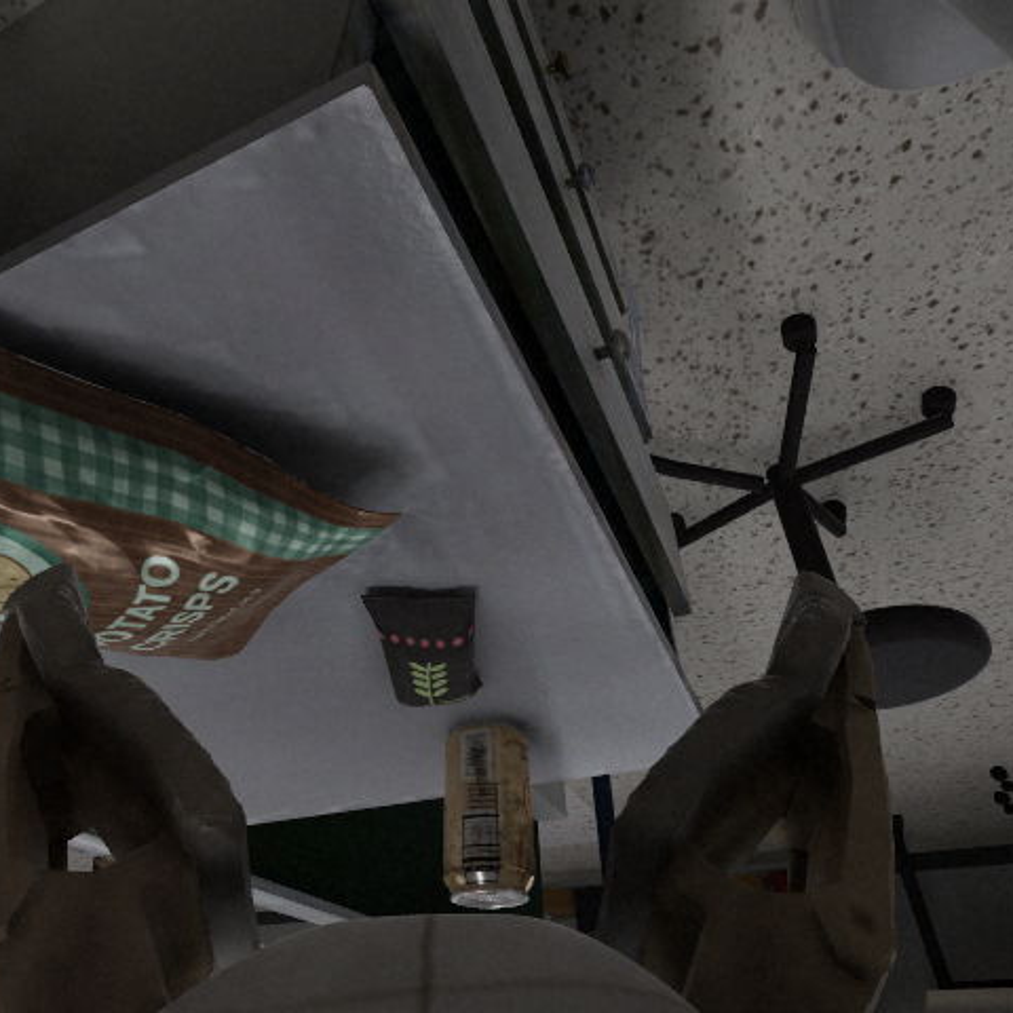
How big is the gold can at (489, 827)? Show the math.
Actual size: about 13.2 cm
Endpoints: (489, 720), (489, 906)
Size in the image = 906 - 720 = 186 px
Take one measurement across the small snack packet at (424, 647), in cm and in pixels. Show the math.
Actual size: about 5.6 cm
Endpoints: (384, 652), (474, 643)
Size in the image = sqrt((474 - 384)^2 + (652 - 643)^2) = 90 px
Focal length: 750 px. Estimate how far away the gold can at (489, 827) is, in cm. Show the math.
Distance = focal length * actual size / size in the image = 750 * 13.2 / 186 = 53.2 cm
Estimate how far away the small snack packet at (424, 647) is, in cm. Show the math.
Distance = focal length * actual size / size in the image = 750 * 5.6 / 90 = 46.7 cm
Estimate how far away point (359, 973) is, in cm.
7.2
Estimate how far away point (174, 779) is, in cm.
10.1
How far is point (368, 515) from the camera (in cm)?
32.2
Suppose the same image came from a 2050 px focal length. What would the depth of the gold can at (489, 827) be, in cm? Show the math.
Distance = focal length * actual size / size in the image = 2050 * 13.2 / 186 = 145.5 cm
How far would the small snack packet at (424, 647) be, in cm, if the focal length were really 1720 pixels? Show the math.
Distance = focal length * actual size / size in the image = 1720 * 5.6 / 90 = 107.0 cm
